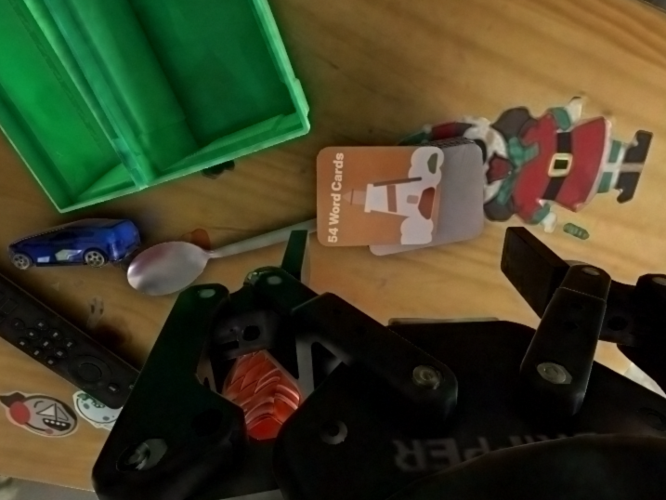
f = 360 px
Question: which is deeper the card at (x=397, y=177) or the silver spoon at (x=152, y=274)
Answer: It would be the silver spoon.

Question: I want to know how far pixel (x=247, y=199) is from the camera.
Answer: 9.3 inches or so.

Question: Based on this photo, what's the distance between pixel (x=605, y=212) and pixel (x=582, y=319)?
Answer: ~7.8 inches

